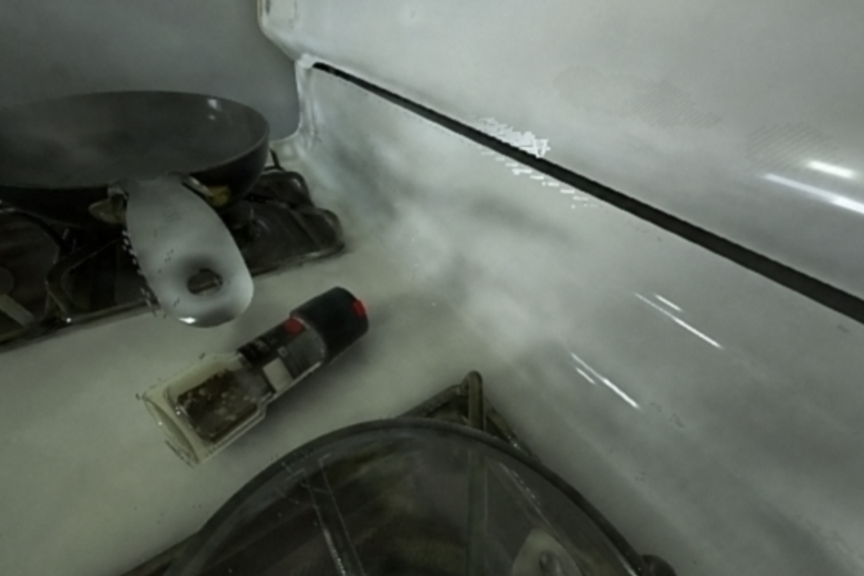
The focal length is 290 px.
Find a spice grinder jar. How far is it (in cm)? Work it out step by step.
Position in the image: (233, 386)
Edge pixels: (217, 352), (261, 419)
Size in the image = √((261 − 217)² + (419 − 352)²) = 80 px
Actual size ≈ 4.1 cm
Depth = focal length × actual size / size in the image = 290 × 4.1 / 80 = 14.9 cm
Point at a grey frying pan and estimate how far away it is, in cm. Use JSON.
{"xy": [65, 169], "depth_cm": 25.0}
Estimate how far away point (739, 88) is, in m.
0.08
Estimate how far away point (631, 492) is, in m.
0.15
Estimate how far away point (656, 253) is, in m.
0.15
